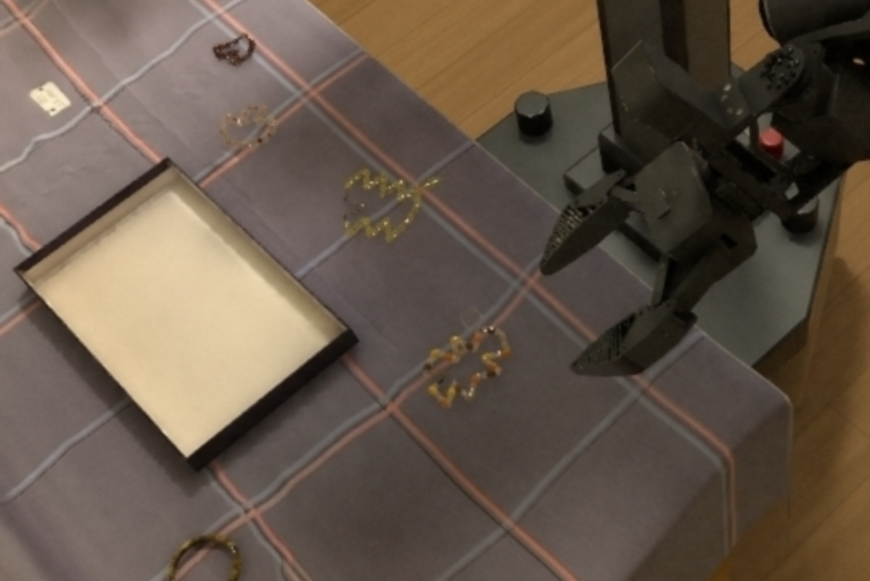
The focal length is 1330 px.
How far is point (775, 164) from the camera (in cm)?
89.9
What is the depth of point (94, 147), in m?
1.438
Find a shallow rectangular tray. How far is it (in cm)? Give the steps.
Pixel: (201, 364)
Edge pixels: (108, 376), (257, 241)
Size in pixels = sqrt((257 - 108)^2 + (376 - 241)^2) = 201 px
Real size: about 19.5 cm
Distance = focal length * real size / size in pixels = 1330 * 19.5 / 201 = 129.0 cm
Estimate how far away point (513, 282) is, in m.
1.295
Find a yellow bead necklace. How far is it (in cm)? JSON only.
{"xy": [364, 221], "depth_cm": 134.6}
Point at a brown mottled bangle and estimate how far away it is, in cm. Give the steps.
Pixel: (211, 539)
Edge pixels: (169, 569), (240, 569)
Size in pixels = 240 - 169 = 71 px
Real size: about 6.4 cm
Distance = focal length * real size / size in pixels = 1330 * 6.4 / 71 = 119.9 cm
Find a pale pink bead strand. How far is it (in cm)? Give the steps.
Pixel: (270, 121)
Edge pixels: (223, 140), (272, 115)
Size in pixels = sqrt((272 - 223)^2 + (140 - 115)^2) = 55 px
Real size: about 5.7 cm
Distance = focal length * real size / size in pixels = 1330 * 5.7 / 55 = 137.8 cm
